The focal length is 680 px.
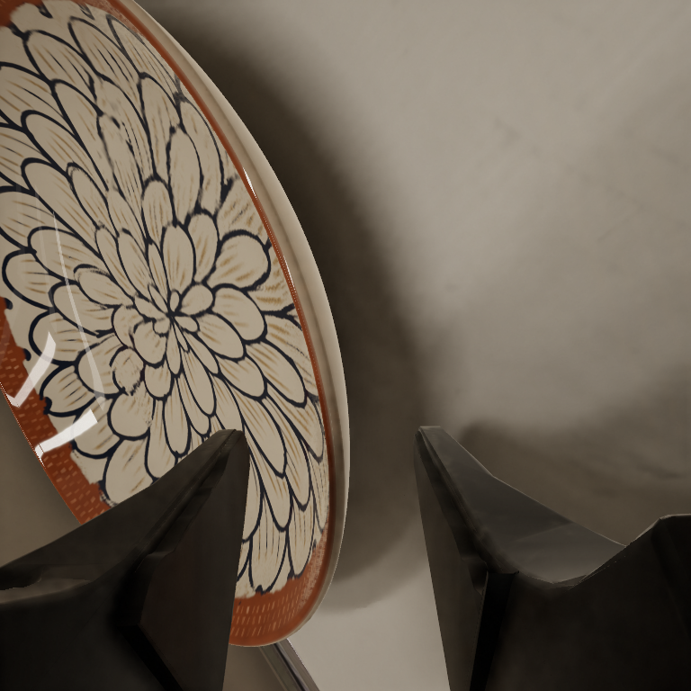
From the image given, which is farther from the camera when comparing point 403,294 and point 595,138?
point 403,294

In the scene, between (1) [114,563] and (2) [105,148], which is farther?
(2) [105,148]

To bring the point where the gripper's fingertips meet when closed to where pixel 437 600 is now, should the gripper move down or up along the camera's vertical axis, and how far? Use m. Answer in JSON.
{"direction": "down", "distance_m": 0.032}

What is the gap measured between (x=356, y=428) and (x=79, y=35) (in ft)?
0.42

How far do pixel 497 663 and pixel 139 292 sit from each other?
183mm

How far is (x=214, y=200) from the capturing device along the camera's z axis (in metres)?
0.18

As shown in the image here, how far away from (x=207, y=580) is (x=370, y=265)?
0.275 ft

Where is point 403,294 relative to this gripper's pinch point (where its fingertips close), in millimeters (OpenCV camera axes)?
(17, -28, 18)

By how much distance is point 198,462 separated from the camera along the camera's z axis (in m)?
0.12

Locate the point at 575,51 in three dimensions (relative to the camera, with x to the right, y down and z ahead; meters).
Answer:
(0.039, -0.049, 0.115)

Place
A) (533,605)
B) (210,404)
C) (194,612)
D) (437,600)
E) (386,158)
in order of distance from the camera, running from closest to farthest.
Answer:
(533,605) < (194,612) < (437,600) < (386,158) < (210,404)

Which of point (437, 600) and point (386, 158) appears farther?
point (386, 158)

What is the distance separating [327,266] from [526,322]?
0.06 m

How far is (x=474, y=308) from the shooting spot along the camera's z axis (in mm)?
147

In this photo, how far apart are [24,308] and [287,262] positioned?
0.19 metres

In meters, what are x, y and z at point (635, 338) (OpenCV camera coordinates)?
(0.053, -0.001, 0.125)

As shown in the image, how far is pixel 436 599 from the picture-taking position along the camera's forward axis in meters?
0.13

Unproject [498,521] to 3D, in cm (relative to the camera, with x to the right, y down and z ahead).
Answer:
(2.0, 2.3, 8.8)

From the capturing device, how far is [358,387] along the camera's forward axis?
0.18 metres

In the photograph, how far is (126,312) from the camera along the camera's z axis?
0.24m

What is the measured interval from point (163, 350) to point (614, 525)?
155 mm

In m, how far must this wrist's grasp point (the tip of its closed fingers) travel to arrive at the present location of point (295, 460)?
0.06

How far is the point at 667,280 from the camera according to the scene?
117mm

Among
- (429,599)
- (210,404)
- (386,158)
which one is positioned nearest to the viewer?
(386,158)

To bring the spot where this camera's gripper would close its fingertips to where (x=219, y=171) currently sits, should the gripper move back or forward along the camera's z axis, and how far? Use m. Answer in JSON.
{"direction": "forward", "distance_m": 0.035}

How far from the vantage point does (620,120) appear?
11.3 cm

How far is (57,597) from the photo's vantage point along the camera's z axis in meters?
0.06
